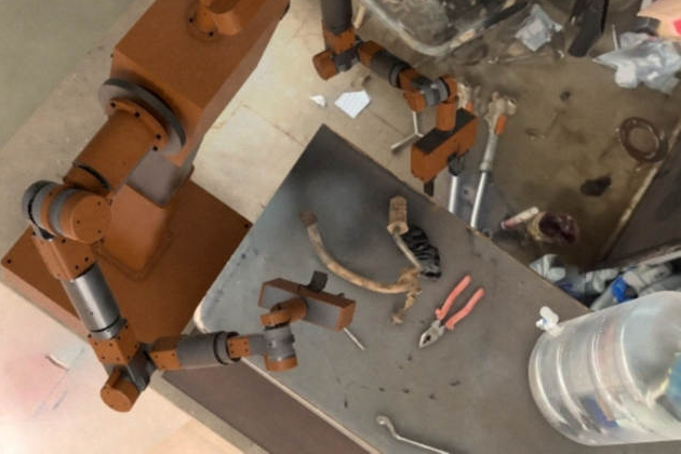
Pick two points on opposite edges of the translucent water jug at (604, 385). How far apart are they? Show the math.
Physical size ~ 29.2 cm
Opposite edges: (604, 309), (604, 445)
Apparent size = 445 - 309 = 136 px
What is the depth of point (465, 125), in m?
1.747
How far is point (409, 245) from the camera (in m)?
1.905
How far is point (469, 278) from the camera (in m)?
1.918
